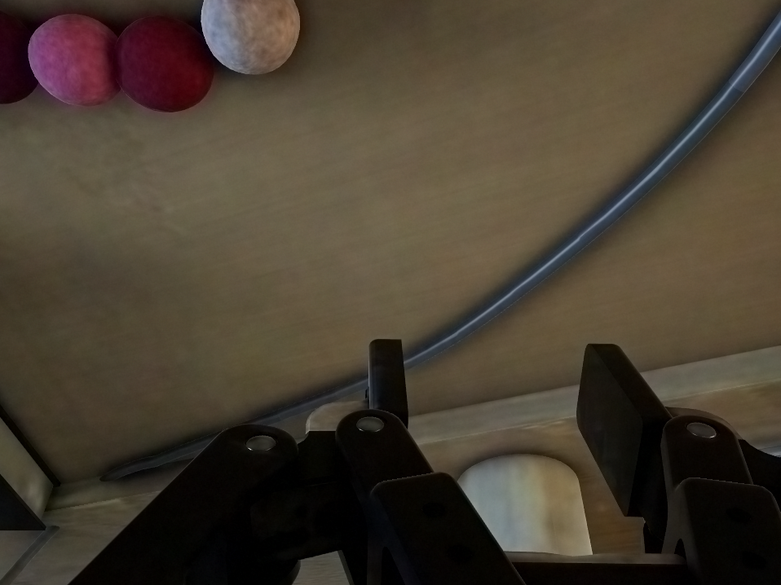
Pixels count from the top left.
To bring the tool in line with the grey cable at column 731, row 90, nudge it right.
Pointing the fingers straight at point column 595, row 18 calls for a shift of 0.039 m right and 0.078 m up.
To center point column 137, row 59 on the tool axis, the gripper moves 0.093 m left and 0.068 m up.
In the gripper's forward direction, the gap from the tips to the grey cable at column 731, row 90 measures 0.080 m.
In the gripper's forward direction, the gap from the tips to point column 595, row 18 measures 0.078 m.
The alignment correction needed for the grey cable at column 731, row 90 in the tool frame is 0.084 m right and 0.058 m up.
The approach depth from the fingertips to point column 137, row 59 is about 0.060 m.
